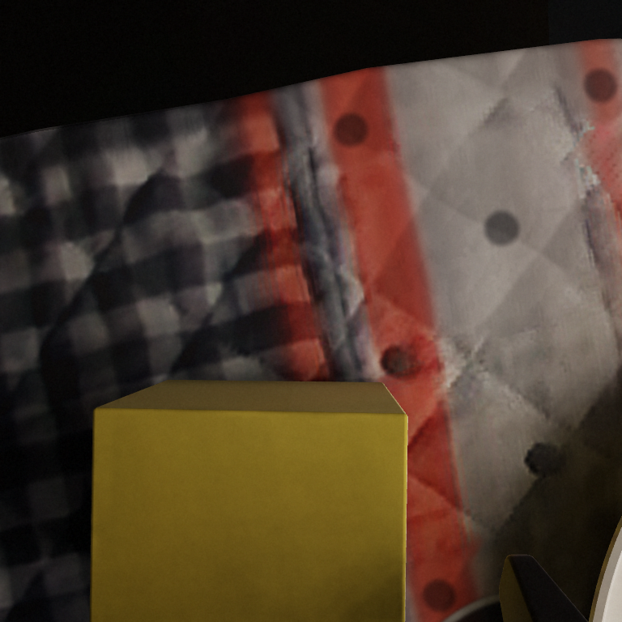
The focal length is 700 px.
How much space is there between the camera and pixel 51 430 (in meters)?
0.185

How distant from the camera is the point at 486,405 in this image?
187 millimetres

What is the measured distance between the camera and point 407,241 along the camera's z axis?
0.609 feet

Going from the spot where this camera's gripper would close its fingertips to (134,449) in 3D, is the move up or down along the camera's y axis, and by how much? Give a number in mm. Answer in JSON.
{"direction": "up", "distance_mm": 19}

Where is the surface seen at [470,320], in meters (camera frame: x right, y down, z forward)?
(0.043, 0.002, 0.186)

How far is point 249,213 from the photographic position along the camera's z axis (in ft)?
0.607

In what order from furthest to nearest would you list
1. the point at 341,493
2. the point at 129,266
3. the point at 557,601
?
the point at 129,266 > the point at 341,493 > the point at 557,601

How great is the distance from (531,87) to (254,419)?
0.394 feet

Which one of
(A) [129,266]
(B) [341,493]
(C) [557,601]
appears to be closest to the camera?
(C) [557,601]

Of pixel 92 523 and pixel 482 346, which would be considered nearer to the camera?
pixel 92 523

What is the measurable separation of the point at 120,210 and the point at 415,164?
0.079m

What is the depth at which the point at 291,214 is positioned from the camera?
0.607 feet

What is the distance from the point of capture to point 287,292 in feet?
0.609

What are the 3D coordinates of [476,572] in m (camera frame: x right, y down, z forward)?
(0.045, 0.070, 0.187)

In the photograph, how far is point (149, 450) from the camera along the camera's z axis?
128 millimetres

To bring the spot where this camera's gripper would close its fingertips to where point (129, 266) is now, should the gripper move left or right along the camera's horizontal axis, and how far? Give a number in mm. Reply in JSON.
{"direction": "left", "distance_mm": 37}

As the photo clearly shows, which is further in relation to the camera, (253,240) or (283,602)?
(253,240)

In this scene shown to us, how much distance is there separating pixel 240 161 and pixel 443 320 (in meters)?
0.069

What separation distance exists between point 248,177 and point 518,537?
0.121 m

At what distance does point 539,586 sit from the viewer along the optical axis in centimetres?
10.7

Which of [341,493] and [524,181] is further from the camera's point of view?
[524,181]

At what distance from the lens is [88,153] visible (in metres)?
0.184

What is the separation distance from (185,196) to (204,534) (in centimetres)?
9.2

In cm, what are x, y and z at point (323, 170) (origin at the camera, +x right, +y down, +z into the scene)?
(0.3, -3.7, 18.5)

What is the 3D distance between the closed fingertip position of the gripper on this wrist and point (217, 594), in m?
0.013

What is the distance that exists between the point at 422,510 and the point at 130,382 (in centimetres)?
8.5

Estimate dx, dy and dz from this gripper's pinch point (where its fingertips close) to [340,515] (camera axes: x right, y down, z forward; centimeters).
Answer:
(1.6, -0.8, 0.8)
